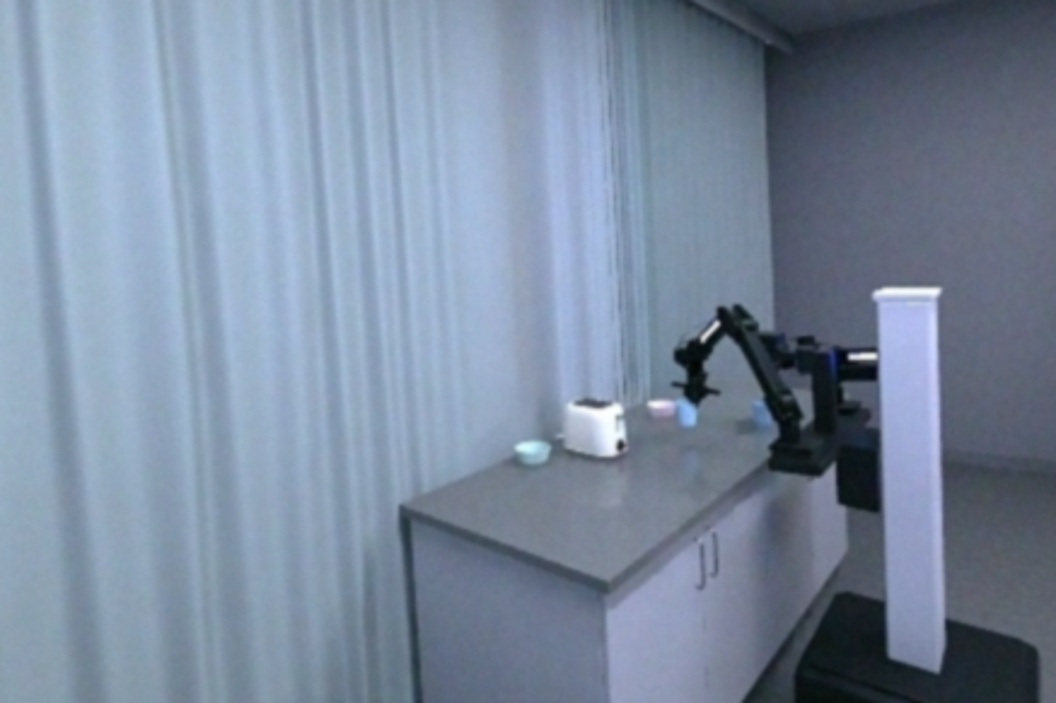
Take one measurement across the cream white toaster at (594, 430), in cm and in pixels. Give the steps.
Actual size ≈ 21.5 cm
Edge pixels: (563, 430), (625, 430)
Size in the image = 625 − 563 = 62 px
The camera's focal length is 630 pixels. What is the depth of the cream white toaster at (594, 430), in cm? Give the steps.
Distance = focal length × actual size / size in the image = 630 × 21.5 / 62 = 218.5 cm
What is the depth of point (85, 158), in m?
1.315
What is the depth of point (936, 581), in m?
1.769
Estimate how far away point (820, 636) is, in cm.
199.7
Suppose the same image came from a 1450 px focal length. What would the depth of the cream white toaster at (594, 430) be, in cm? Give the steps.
Distance = focal length × actual size / size in the image = 1450 × 21.5 / 62 = 502.8 cm
